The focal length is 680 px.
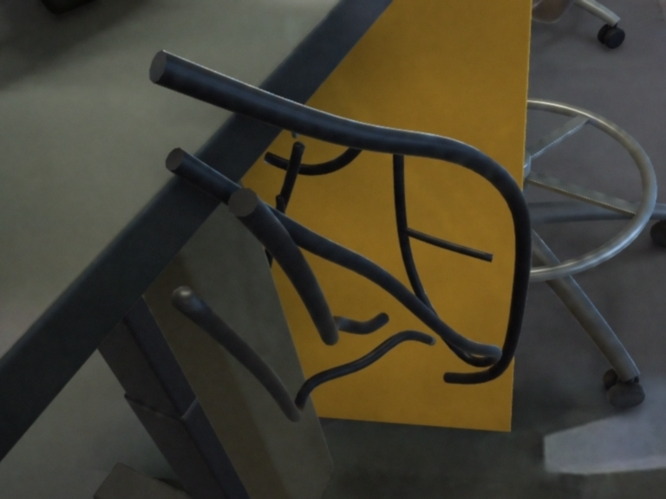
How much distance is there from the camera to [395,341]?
13.78 inches

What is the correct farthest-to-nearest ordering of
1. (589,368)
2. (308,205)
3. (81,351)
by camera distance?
(589,368), (308,205), (81,351)

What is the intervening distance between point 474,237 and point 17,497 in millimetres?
959

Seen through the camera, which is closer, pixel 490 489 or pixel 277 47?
pixel 277 47

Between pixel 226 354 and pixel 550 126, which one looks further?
pixel 550 126

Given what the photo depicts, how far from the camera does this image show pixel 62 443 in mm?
1295

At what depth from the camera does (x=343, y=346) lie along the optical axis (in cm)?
108.0

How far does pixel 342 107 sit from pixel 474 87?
0.473 feet

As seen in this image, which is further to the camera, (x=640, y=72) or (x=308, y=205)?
(x=640, y=72)

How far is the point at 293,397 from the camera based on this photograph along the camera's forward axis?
0.457 metres

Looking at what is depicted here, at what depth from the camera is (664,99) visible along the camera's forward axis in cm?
176.2

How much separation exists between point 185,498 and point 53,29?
97.7cm

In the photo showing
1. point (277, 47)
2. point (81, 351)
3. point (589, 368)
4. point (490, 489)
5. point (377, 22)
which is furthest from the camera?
point (589, 368)

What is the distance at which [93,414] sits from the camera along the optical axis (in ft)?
4.370

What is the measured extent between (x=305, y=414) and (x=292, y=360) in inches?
2.30

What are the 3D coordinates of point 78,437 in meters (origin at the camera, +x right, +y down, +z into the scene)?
(-0.490, 0.363, 1.298)

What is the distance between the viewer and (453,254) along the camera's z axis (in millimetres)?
889

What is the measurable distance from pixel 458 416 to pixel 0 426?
1.101 meters

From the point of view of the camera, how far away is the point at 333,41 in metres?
0.216

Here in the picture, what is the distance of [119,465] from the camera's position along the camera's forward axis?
3.738ft

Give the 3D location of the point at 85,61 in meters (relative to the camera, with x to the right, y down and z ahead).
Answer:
(-0.079, -0.060, 0.214)

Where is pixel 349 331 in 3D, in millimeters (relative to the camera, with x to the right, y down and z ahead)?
(8, 41, 342)

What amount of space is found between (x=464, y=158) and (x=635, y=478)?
1048 millimetres
